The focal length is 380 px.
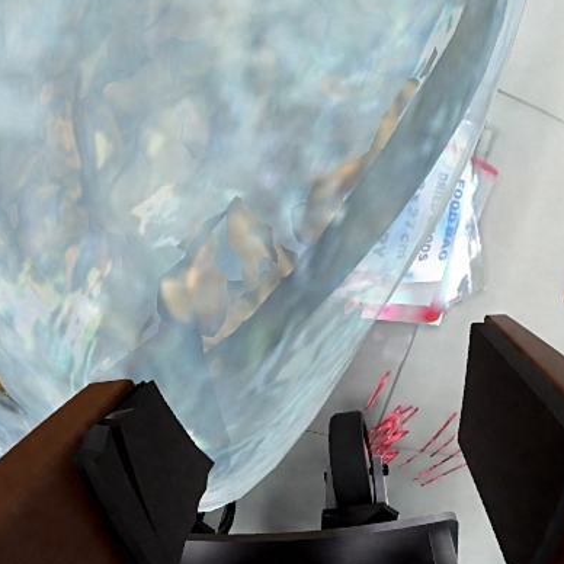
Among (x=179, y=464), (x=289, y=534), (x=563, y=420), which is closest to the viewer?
(x=563, y=420)

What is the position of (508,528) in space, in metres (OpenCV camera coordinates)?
(0.029, 0.032, 0.035)

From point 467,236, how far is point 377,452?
402mm

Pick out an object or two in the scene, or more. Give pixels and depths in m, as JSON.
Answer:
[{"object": "clear plastic bags", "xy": [433, 317], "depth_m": 0.511}]

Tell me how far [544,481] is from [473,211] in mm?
505

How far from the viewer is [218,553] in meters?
0.319

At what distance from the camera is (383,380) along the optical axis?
1.830ft

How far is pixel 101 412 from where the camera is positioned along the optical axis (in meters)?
0.039

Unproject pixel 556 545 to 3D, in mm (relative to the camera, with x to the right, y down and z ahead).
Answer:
(30, 29, 26)

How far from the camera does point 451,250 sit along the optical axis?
0.481 m

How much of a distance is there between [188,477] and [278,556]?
13.77 inches

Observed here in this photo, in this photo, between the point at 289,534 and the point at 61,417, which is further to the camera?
the point at 289,534

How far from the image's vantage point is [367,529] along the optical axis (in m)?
0.284

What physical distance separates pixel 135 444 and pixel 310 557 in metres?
0.365

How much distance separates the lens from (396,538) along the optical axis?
0.279 m

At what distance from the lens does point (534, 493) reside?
30mm

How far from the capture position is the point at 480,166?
44.2 cm

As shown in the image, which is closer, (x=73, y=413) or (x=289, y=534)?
(x=73, y=413)
